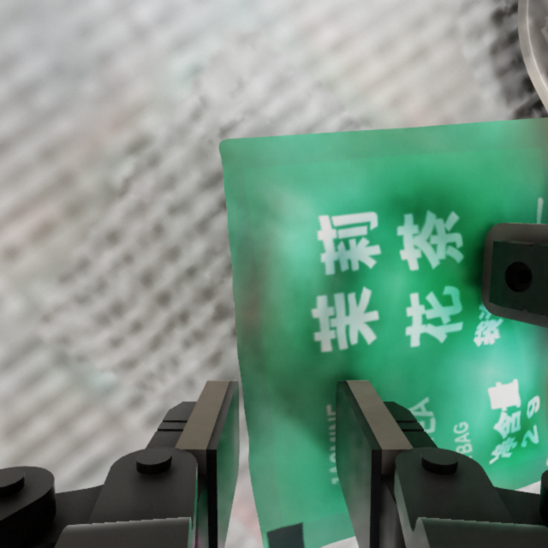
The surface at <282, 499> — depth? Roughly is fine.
about 12 centimetres
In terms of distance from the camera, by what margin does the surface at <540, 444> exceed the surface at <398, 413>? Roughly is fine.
about 4 centimetres
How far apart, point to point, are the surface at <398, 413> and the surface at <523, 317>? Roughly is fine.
about 4 centimetres
